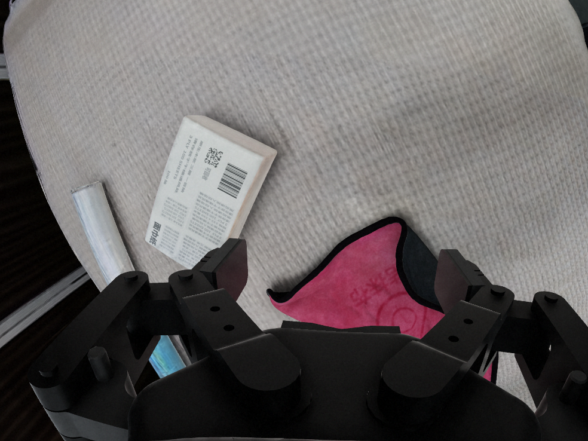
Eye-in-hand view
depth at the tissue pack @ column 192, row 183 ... 29.8 cm.
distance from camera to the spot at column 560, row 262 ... 31.9 cm.
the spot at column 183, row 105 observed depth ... 33.4 cm.
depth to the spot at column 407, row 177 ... 32.2 cm.
